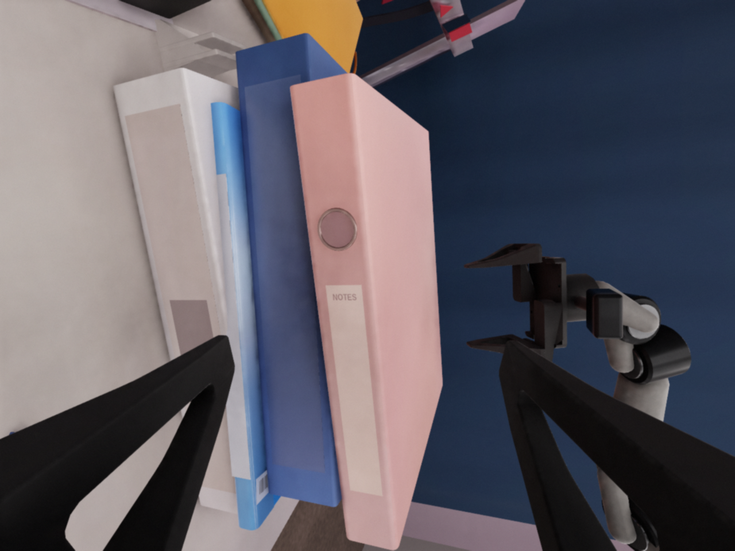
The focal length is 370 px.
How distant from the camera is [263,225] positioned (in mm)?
260

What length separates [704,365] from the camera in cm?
132.0

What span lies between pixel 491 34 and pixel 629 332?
4.026 ft

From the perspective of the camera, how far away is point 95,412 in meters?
0.067

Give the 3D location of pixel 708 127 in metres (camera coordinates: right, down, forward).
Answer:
(1.046, -0.455, 1.136)

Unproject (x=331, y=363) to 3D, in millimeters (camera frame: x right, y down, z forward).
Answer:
(-24, 58, 244)

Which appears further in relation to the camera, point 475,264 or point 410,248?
point 475,264

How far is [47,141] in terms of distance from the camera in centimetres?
21.1

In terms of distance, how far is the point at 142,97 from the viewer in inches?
9.44

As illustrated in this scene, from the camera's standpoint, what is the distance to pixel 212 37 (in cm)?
26.6

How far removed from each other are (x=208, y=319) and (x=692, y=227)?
1524 mm

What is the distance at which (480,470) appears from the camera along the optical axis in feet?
5.621

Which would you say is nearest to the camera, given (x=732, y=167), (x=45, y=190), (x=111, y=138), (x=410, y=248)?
(x=45, y=190)

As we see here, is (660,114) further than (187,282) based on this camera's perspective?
Yes

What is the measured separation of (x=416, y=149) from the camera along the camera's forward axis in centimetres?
35.1

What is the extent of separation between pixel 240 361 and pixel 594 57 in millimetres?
1440

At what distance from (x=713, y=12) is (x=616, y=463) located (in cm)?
159.7
